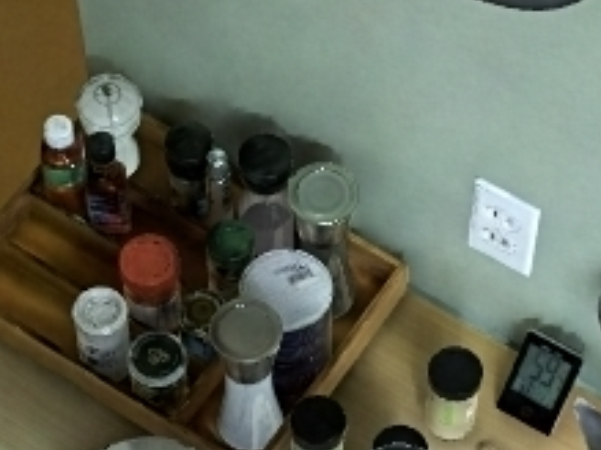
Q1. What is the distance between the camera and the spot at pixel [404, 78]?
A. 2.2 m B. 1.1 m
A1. A. 2.2 m

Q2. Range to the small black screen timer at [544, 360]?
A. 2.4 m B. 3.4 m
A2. A. 2.4 m

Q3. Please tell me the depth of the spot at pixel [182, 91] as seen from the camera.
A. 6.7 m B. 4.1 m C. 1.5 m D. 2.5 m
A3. D. 2.5 m

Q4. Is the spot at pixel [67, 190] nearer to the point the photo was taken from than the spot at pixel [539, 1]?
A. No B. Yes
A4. A. No

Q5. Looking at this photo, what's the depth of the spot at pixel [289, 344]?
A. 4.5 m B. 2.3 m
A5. B. 2.3 m

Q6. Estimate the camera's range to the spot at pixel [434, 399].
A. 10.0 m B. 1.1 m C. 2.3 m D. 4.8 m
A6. C. 2.3 m

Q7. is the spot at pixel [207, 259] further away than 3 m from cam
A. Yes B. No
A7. B. No

